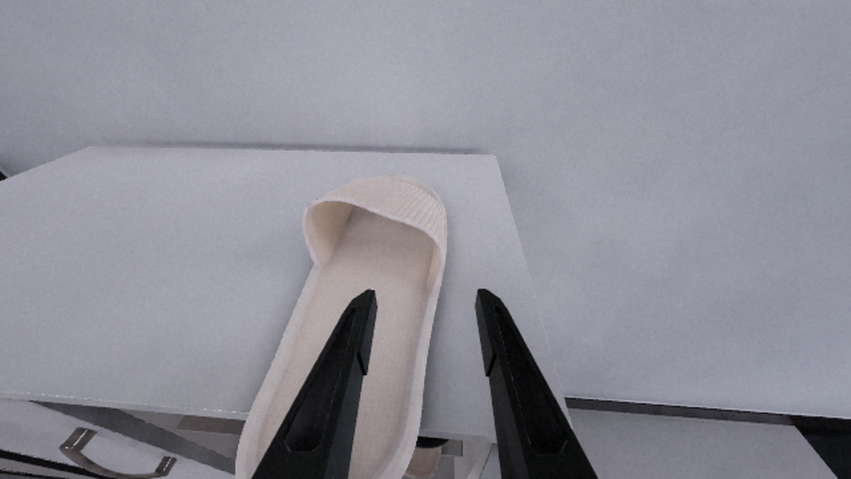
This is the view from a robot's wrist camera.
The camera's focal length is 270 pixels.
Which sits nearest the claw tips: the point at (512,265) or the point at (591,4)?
point at (512,265)

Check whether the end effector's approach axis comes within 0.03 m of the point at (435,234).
Yes.

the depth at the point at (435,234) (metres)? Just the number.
0.167

